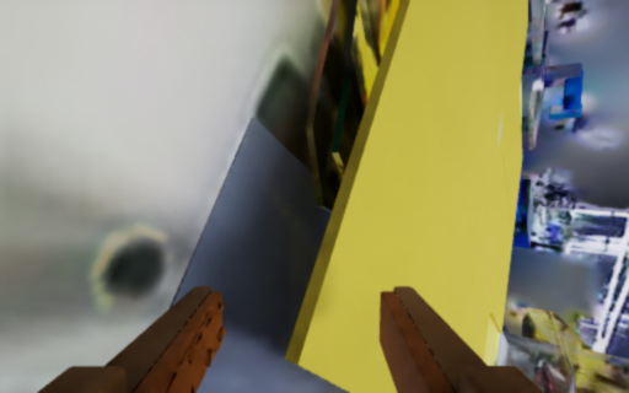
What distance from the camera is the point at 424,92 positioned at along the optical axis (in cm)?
13.9

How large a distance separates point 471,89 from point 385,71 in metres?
0.13

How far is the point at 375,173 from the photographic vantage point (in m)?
0.11

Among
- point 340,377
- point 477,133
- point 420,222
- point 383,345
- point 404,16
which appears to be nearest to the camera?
point 383,345

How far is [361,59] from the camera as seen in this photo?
0.13m

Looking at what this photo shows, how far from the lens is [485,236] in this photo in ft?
1.00

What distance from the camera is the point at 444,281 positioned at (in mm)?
189

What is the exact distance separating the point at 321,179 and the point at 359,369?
6.6 centimetres

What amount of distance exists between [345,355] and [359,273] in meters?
0.02

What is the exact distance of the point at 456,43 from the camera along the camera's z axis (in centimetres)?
17.5

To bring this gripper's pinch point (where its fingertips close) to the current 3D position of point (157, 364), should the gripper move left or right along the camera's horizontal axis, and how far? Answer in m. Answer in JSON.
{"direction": "left", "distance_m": 0.020}

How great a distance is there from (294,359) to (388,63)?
0.300 feet

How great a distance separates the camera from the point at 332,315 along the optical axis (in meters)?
0.09

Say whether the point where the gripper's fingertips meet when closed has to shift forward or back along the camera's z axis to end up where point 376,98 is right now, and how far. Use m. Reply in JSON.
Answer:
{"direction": "forward", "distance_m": 0.029}

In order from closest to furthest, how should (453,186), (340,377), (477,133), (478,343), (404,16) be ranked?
(340,377), (404,16), (453,186), (477,133), (478,343)

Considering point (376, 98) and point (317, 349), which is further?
point (376, 98)

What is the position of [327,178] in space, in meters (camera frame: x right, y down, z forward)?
(0.005, -0.007, 0.135)

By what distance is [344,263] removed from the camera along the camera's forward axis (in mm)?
94

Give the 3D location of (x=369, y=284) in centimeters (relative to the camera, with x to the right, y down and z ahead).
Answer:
(1.7, 2.8, 10.8)

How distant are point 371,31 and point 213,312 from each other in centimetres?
11.1

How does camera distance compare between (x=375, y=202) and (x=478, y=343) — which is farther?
(x=478, y=343)

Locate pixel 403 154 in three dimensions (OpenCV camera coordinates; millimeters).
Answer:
(33, -15, 125)

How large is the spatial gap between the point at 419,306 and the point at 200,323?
0.04 metres

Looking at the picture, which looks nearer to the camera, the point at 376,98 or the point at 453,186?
the point at 376,98

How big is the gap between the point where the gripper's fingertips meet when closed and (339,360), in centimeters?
2.8

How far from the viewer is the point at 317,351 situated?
8.6 centimetres

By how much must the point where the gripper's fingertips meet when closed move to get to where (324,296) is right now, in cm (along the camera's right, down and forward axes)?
(0.5, -0.2, 1.0)
